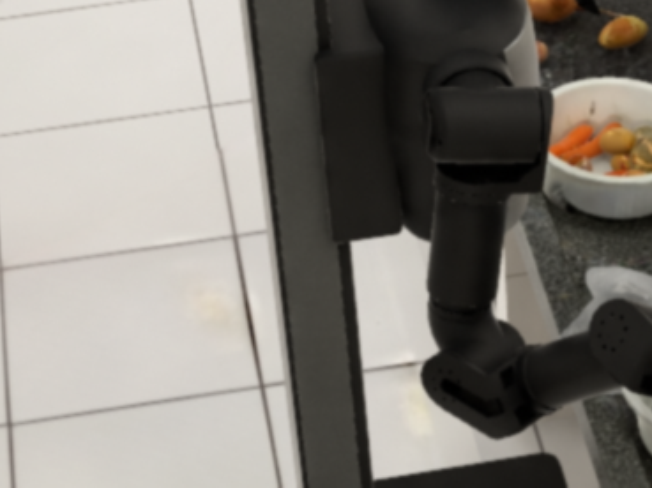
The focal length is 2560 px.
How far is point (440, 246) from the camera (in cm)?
295.2
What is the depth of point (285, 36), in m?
2.98
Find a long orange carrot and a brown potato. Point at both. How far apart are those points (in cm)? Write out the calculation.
Long orange carrot: pixel (580, 135), depth ≈ 371.6 cm
Brown potato: pixel (612, 137), depth ≈ 367.6 cm
Gap in the image plane ≈ 4.3 cm
Depth gap = 371.6 - 367.6 = 4.0 cm
Total distance = √(gap in the image plane² + depth gap²) = √(4.3² + 4.0²) = 5.9 cm
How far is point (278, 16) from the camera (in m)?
2.96
